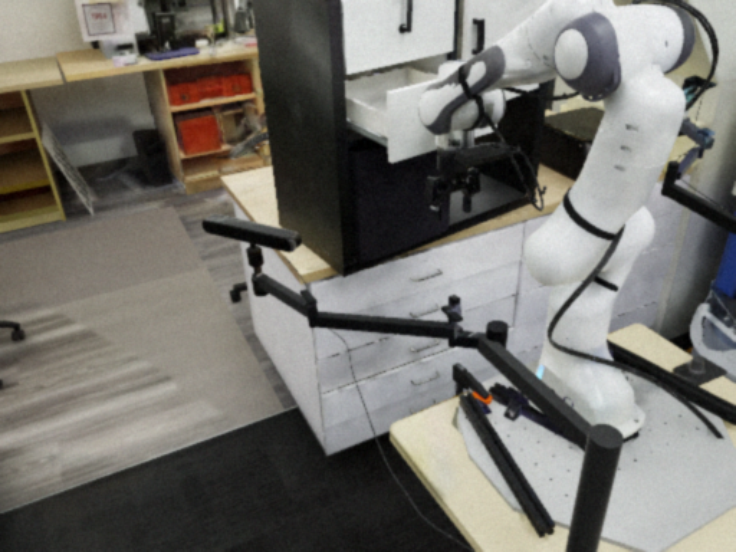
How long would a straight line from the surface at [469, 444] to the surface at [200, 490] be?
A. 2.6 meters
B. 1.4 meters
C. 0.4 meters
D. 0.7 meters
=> B.
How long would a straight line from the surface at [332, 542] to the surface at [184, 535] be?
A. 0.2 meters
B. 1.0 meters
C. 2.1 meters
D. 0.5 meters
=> D.
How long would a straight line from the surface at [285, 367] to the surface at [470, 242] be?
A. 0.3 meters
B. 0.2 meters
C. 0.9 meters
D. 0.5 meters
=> C.
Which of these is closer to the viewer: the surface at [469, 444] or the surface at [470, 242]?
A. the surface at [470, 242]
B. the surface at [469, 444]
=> B.
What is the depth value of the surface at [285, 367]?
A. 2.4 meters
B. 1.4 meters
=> A.
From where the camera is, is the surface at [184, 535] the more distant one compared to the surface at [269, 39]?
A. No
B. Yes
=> B.
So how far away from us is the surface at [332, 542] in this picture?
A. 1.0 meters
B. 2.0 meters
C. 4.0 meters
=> B.
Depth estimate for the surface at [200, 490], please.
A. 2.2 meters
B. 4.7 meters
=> A.
